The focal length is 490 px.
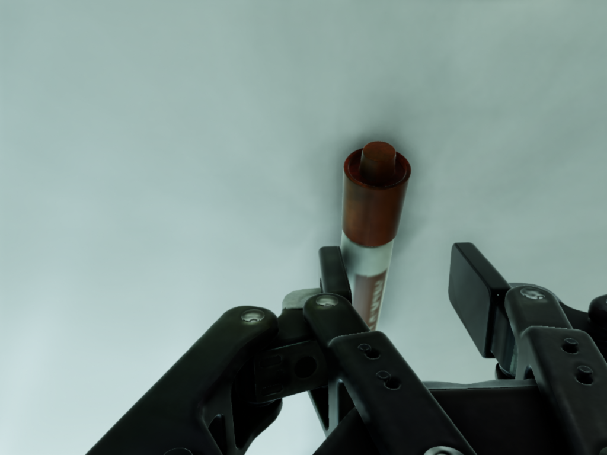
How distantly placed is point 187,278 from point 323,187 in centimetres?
6.8

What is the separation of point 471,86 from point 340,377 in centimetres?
8.8

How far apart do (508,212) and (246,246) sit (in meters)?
0.095

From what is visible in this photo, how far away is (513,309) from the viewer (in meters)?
0.116

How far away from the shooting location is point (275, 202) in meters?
0.161

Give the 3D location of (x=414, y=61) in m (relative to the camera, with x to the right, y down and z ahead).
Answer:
(0.029, -0.043, 0.127)

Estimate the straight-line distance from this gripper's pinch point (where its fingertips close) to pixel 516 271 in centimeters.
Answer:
6.6

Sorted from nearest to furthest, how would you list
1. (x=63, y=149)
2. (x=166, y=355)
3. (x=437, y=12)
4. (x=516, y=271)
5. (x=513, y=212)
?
(x=437, y=12) → (x=63, y=149) → (x=513, y=212) → (x=516, y=271) → (x=166, y=355)

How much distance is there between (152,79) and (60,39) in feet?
0.073

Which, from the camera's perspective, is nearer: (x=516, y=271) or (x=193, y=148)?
(x=193, y=148)

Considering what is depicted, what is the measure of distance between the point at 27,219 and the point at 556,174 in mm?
175

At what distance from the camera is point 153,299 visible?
197 millimetres

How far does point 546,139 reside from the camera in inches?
5.91

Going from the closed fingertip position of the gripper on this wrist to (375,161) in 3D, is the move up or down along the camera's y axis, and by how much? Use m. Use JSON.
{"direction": "up", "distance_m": 0.032}

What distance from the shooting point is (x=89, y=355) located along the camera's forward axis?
0.225 m

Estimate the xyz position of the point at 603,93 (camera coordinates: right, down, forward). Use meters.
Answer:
(0.086, -0.038, 0.139)

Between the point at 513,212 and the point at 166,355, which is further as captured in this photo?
the point at 166,355

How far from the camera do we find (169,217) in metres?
0.163

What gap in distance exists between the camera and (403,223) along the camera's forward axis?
174mm

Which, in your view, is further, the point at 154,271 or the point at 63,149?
the point at 154,271

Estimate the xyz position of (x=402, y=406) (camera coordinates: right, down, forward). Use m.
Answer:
(0.016, 0.029, 0.078)

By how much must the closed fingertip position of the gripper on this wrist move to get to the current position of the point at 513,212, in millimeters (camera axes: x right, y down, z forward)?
(44, -20, 6)

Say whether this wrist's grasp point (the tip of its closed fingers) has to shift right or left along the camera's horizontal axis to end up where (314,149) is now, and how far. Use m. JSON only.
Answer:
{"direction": "left", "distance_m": 0.028}

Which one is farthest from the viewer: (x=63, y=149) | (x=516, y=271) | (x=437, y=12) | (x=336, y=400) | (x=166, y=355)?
(x=166, y=355)

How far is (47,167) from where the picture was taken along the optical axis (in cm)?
14.4

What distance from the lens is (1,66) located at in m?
0.120

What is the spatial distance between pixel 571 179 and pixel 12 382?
0.860ft
